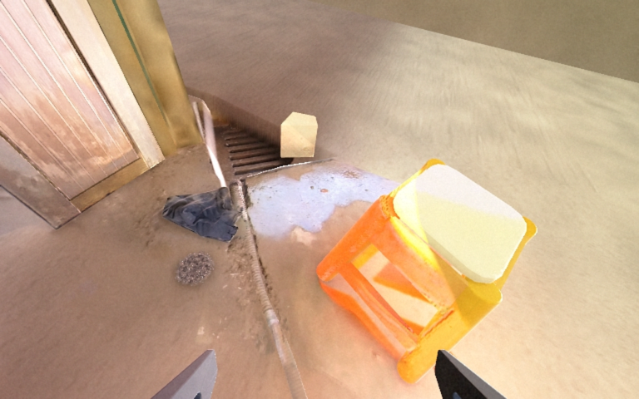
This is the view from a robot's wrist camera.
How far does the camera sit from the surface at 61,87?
About 49.0 cm from the camera.
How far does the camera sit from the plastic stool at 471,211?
About 37.8 cm from the camera.
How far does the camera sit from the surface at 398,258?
About 38.3 cm from the camera.
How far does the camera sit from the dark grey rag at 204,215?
About 61.8 cm from the camera.
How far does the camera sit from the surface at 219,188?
About 70.6 cm from the camera.
